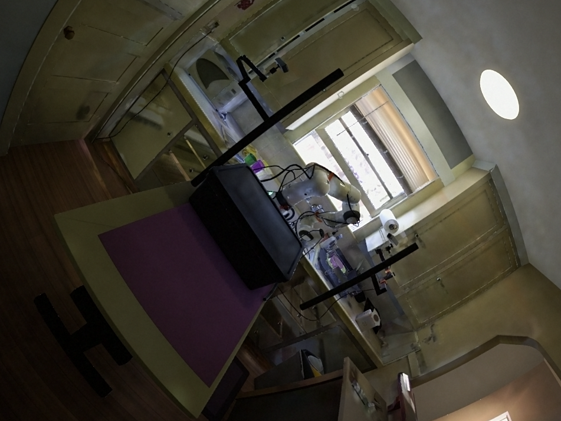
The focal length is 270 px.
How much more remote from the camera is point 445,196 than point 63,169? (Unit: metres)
Point 445,196 is farther by 0.35 m.
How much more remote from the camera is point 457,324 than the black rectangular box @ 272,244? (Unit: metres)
Point 457,324 is farther by 0.69 m.
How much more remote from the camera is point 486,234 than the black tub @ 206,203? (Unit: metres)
Point 486,234 is farther by 0.67 m.
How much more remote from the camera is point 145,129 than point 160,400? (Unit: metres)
Point 145,129 is farther by 0.59 m.
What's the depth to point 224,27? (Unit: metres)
Depth: 1.65 m.
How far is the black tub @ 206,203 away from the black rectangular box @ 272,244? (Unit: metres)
About 0.30 m.
